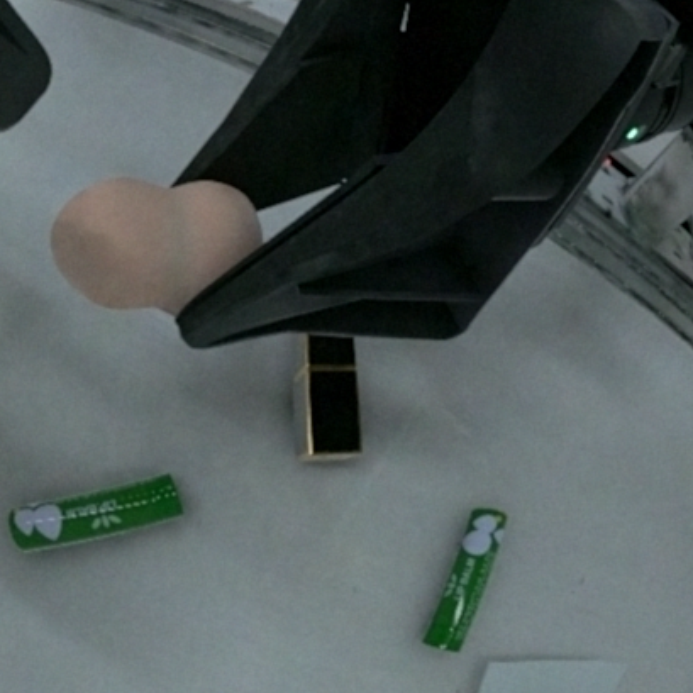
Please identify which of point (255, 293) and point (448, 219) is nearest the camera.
point (448, 219)
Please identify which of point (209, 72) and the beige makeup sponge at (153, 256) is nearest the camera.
beige makeup sponge at (153, 256)
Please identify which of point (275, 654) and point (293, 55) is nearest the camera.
point (293, 55)
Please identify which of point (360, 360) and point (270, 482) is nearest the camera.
point (270, 482)
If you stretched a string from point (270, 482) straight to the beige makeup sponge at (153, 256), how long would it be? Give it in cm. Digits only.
13
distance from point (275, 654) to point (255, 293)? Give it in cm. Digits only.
16
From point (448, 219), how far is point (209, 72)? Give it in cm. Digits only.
27
